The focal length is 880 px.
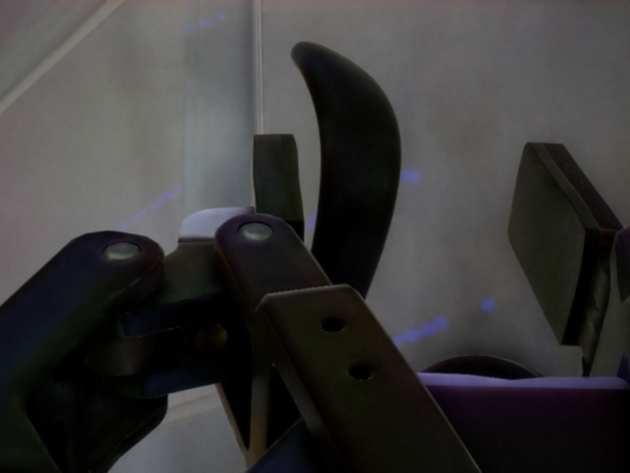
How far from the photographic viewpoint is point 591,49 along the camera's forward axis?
0.211m

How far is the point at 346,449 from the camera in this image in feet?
0.263

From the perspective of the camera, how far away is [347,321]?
0.321 feet

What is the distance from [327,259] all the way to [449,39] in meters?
0.097

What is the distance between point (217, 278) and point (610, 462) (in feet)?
0.186

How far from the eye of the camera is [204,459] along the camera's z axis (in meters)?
0.281

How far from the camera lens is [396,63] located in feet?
0.854

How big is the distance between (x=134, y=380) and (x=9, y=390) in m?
0.031

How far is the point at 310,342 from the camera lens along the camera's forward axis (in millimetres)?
94

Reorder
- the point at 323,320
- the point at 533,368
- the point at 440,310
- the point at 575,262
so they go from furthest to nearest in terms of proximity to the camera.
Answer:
the point at 440,310 → the point at 533,368 → the point at 575,262 → the point at 323,320

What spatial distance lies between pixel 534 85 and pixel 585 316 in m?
0.097

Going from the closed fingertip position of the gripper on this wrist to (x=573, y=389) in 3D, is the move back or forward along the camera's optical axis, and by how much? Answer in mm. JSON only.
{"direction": "back", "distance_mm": 72}

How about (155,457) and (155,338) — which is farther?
(155,457)

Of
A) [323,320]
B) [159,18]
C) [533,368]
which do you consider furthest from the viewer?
[159,18]

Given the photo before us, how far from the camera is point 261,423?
4.19 inches

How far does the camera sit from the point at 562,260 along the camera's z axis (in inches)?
5.81

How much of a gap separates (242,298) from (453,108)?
5.64 inches

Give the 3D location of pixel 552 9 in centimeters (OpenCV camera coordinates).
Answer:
(6.0, -5.7, 22.3)

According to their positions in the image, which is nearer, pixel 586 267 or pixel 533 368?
pixel 586 267

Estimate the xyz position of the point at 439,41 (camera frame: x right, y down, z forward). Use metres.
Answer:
(0.035, -0.055, 0.249)

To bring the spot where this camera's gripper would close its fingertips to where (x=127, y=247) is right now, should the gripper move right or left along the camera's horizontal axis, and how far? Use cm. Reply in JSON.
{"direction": "left", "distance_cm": 4.2}

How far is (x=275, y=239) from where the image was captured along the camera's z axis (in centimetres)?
12.1

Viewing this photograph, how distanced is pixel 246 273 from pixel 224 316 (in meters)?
0.011

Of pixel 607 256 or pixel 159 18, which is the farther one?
pixel 159 18

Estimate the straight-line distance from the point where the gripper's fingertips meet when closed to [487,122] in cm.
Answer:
6.6

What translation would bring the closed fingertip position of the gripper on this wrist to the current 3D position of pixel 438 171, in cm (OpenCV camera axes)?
(1.6, -0.8, 6.5)

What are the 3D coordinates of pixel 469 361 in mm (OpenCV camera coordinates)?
(36, 29, 207)
